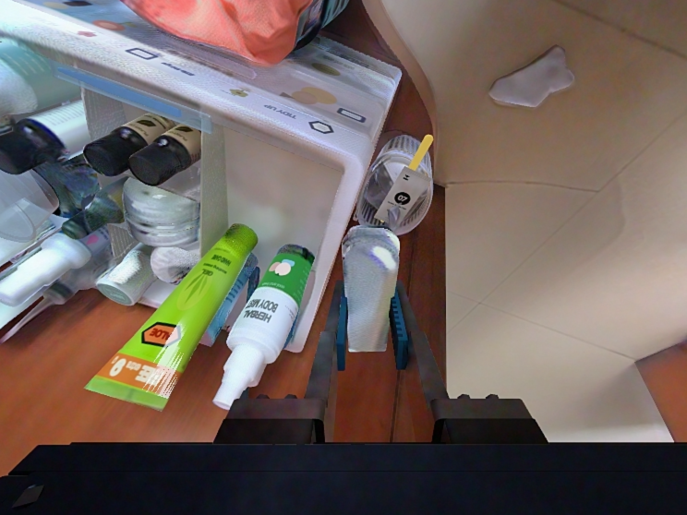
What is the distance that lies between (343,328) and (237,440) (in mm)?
61

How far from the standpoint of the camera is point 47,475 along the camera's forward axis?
6.4 centimetres

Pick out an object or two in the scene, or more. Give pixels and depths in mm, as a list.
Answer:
- black capped white bottle (65, 134): 197 mm

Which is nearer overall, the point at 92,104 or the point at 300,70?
the point at 92,104

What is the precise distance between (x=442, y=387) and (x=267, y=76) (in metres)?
0.246

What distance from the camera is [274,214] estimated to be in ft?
0.842

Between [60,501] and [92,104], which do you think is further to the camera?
[92,104]

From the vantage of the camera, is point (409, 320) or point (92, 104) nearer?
point (409, 320)

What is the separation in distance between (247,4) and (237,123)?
0.400ft

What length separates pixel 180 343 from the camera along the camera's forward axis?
20.2 centimetres

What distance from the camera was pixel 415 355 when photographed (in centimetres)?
10.1

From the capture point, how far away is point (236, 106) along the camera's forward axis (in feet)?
0.601

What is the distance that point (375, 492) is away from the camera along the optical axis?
57mm

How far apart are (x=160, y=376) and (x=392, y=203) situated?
0.317 metres

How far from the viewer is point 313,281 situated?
0.226 meters

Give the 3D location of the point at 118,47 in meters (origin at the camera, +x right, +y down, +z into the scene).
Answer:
(-0.138, -0.131, 0.192)

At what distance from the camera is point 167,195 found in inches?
8.60

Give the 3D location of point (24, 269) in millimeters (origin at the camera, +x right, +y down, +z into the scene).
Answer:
(-221, 9, 219)
